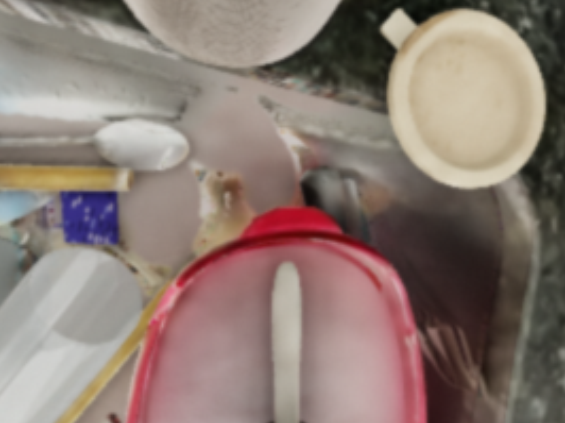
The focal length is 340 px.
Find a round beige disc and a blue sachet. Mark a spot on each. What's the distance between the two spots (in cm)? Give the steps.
Round beige disc: at (440, 75), depth ≈ 15.1 cm
Blue sachet: at (88, 207), depth ≈ 22.7 cm
Difference in the image plane ≈ 21.4 cm
Depth difference = 22.7 - 15.1 = 7.6 cm
Total distance = √(difference in the image plane² + depth difference²) = √(21.4² + 7.6²) = 22.7 cm
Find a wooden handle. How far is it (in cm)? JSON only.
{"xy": [41, 175], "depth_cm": 21.1}
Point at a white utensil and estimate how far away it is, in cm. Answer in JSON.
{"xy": [289, 417], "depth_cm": 15.3}
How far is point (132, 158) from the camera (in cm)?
23.6
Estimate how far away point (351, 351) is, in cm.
18.5
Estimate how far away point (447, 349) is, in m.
0.204
